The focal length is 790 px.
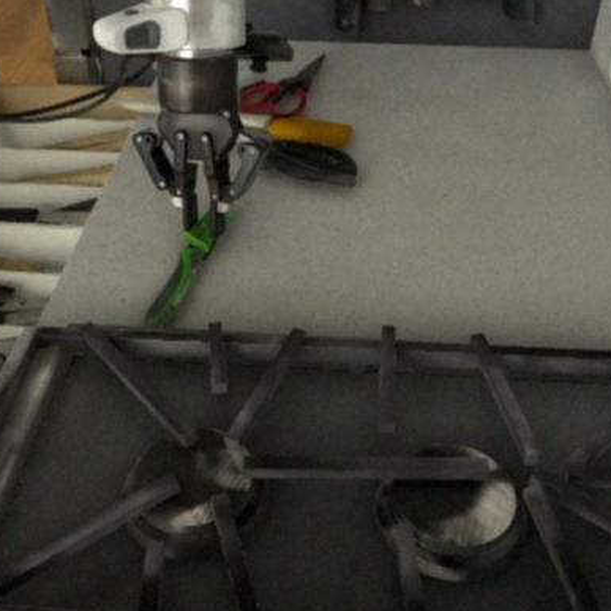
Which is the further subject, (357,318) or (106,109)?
(106,109)

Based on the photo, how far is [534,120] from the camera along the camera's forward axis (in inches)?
39.19

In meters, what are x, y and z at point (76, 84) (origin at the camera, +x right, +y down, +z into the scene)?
(-0.373, -0.359, 1.278)

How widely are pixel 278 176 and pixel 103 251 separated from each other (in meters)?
0.222

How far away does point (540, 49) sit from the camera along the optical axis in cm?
116.1

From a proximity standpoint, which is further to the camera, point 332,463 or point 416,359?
point 416,359

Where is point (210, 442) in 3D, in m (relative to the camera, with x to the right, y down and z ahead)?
(-0.067, 0.097, 0.567)

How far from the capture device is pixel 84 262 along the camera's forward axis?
77.3 centimetres

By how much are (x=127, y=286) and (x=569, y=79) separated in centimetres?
69.6

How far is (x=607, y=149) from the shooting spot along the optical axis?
3.093 ft

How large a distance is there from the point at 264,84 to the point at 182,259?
0.387m

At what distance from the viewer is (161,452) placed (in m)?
0.560

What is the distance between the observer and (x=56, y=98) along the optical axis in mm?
1228

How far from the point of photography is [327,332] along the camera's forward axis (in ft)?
2.297

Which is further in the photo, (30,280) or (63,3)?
(63,3)

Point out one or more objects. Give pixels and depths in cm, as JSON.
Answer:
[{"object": "stove grate", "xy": [581, 597], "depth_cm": 46.7}]

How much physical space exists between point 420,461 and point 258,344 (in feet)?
0.546

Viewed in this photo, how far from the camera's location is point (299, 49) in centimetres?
115.8
